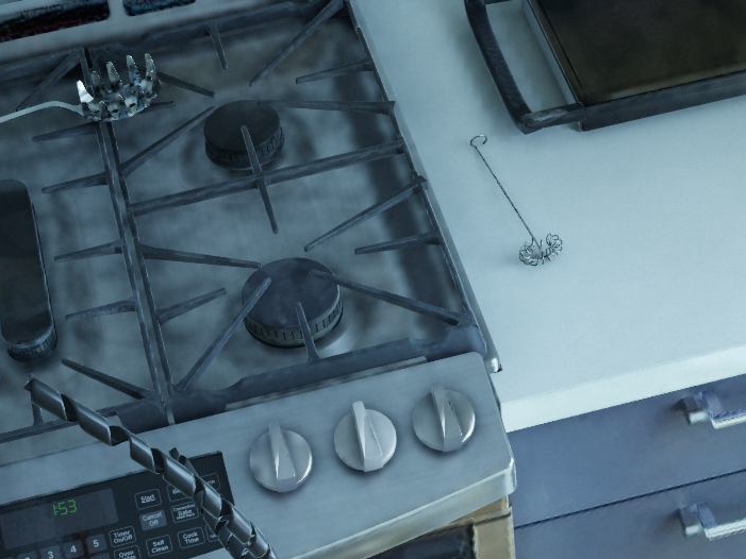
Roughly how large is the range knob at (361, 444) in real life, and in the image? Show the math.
Physical size ≈ 5.2 cm
Opposite edges: (348, 465), (382, 414)
Size in the image = √((382 − 348)² + (465 − 414)²) = 61 px
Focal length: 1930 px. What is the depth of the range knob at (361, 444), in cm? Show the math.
Distance = focal length × physical size / size in the image = 1930 × 5.2 / 61 = 164.5 cm
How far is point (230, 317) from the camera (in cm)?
178.0
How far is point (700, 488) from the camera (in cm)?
183.5
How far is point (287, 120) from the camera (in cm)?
195.2
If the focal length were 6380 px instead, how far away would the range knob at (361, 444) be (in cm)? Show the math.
Distance = focal length × physical size / size in the image = 6380 × 5.2 / 61 = 543.9 cm
